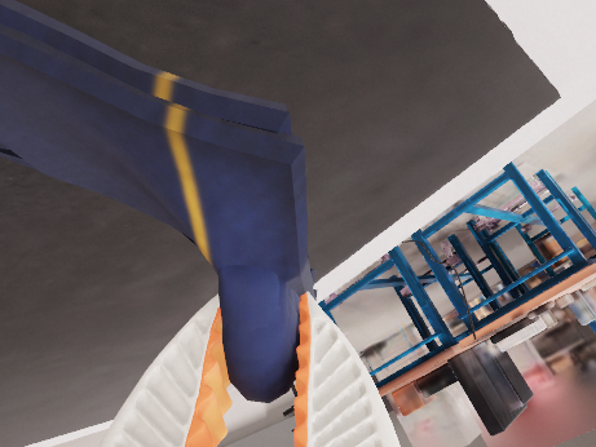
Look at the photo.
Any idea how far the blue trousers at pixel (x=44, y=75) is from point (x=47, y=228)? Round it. 36 cm
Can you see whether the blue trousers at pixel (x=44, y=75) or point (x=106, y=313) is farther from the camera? point (x=106, y=313)
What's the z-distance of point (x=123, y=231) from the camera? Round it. 45 cm
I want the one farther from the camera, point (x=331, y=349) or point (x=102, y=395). point (x=102, y=395)
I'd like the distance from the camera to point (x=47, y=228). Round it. 40 cm
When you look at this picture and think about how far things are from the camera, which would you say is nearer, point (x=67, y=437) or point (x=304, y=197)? point (x=304, y=197)
